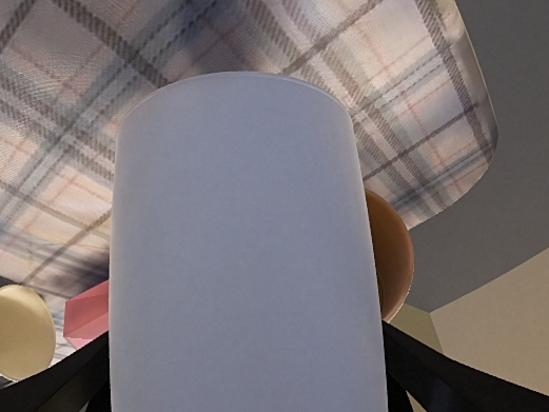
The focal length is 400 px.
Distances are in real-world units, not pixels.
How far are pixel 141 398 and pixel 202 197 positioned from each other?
4.2cm

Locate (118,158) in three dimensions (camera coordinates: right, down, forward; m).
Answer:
(-0.040, -0.012, 0.096)

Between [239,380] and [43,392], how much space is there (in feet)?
0.122

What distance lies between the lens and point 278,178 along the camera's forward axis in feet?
0.262

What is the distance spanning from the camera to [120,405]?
0.073 m

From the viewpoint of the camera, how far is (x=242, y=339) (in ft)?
0.223

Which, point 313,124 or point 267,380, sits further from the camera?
point 313,124

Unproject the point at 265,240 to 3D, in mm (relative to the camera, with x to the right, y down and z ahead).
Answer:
(-2, 6, 75)

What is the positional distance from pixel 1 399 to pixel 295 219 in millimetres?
66

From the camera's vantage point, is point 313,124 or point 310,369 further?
point 313,124

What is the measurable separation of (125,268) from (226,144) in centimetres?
3.4

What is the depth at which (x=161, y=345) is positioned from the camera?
0.070m

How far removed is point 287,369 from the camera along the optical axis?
0.067m

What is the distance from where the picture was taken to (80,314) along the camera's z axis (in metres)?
0.239

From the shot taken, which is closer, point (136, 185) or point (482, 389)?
point (482, 389)

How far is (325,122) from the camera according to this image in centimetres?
9.2

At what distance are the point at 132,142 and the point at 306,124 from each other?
41 mm

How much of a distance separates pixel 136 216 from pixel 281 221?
3.1cm

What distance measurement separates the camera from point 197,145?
81 mm

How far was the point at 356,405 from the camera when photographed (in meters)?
0.071

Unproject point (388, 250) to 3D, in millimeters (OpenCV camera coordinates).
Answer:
(68, 27, 233)
